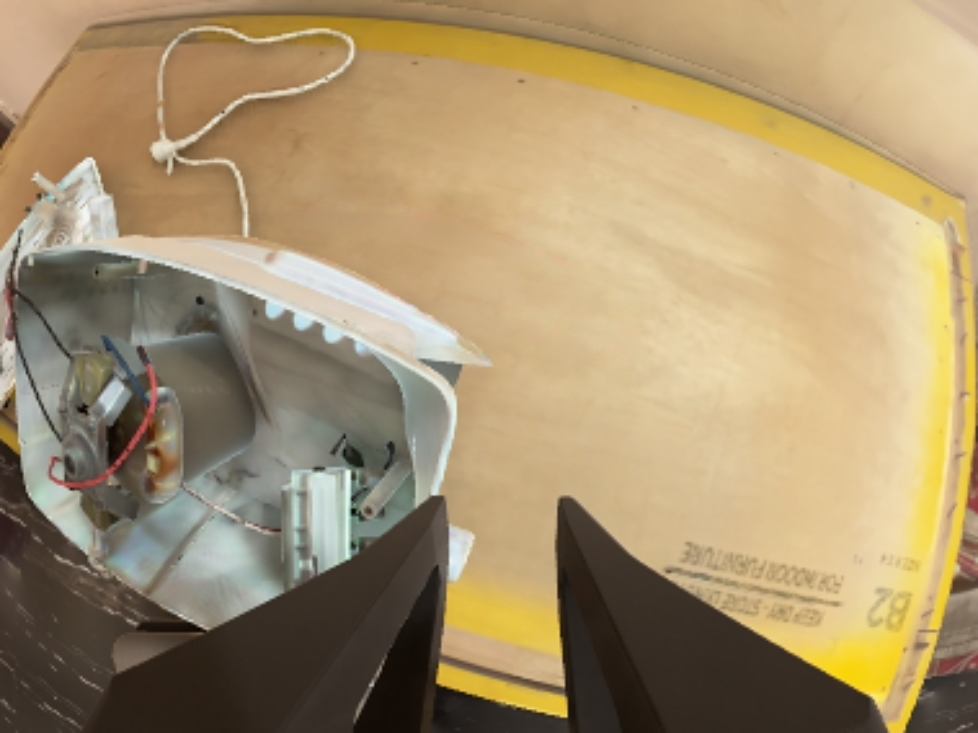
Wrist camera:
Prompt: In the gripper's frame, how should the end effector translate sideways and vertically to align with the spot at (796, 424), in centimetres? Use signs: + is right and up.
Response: [17.9, -7.4]

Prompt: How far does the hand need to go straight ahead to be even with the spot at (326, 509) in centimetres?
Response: 7.2

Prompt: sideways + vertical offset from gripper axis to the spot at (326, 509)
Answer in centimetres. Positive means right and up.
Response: [-7.6, -5.9]

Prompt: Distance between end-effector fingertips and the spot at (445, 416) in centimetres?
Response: 5.1

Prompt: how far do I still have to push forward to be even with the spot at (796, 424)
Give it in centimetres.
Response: 16.7

